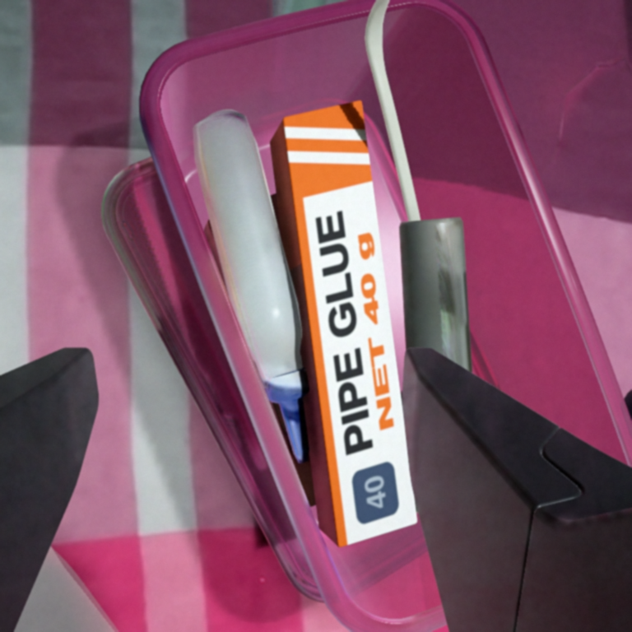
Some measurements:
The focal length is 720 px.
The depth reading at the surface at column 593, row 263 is 32.0 cm.
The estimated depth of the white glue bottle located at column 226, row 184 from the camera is 23.3 cm.
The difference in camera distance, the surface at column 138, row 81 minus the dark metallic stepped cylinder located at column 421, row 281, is 4.5 cm.
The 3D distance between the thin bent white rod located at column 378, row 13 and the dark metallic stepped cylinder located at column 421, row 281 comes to 8.1 cm.
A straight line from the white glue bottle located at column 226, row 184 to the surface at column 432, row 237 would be 6.9 cm long.
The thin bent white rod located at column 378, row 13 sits 20.8 cm from the camera.
